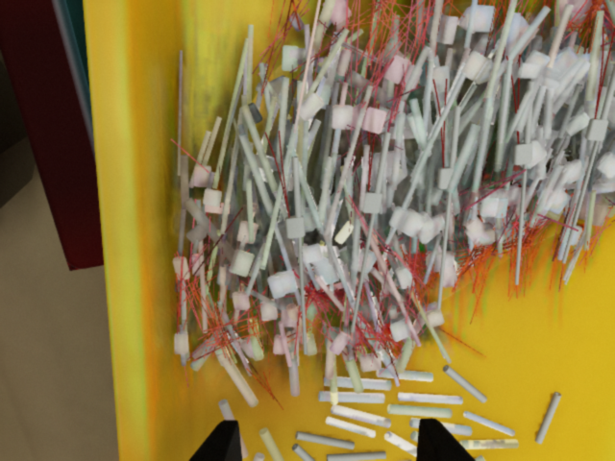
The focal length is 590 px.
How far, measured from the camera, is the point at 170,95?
0.627 ft

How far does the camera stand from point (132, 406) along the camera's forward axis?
0.203 metres

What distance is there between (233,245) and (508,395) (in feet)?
0.481

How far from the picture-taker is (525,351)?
260 millimetres

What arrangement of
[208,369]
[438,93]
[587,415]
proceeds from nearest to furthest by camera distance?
[438,93]
[208,369]
[587,415]

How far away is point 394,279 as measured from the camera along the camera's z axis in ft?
0.749

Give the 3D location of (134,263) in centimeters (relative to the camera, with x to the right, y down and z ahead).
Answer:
(-5.5, 1.0, 18.5)

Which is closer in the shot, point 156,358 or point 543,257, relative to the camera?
point 156,358

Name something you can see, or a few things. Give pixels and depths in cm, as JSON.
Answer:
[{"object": "white connector", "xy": [374, 207], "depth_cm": 19.8}, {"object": "grey connector", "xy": [297, 231], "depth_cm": 19.7}, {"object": "pale cylinder", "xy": [423, 376], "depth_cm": 25.2}]

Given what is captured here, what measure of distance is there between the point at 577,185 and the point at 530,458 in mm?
144

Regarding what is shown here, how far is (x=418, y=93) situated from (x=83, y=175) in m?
0.356

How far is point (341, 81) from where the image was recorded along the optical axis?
0.195 m

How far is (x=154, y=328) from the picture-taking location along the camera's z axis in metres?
0.199

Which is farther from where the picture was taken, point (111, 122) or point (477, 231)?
point (477, 231)

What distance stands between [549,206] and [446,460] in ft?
0.499

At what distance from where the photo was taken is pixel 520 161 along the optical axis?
0.656 feet

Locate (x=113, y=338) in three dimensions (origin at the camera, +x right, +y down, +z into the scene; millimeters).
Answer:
(-64, 36, 193)

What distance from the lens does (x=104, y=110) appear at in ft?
0.549
